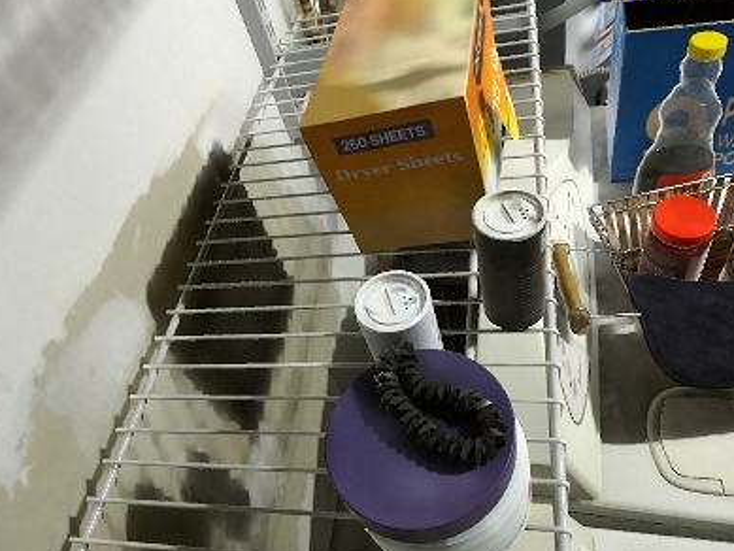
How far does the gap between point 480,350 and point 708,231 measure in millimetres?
280

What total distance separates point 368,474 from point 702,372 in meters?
0.43

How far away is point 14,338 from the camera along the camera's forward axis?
35.8 cm

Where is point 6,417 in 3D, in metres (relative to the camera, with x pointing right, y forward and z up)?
(-0.217, 0.351, -0.087)

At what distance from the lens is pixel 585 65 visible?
110.7cm

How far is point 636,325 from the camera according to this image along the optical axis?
0.70 meters

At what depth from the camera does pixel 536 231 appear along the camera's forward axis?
310 millimetres

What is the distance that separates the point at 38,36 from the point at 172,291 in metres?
0.22

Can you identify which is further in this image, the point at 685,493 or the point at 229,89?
the point at 229,89

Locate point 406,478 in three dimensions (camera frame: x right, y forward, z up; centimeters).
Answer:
(1.7, 24.6, -8.8)

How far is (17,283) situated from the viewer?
0.36 metres

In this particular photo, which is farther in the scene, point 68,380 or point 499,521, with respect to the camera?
point 68,380

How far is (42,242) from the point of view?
1.257 ft

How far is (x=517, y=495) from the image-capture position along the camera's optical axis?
0.848 ft

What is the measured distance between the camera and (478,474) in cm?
24.0

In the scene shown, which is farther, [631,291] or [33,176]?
[631,291]

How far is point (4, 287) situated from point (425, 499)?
0.28 m
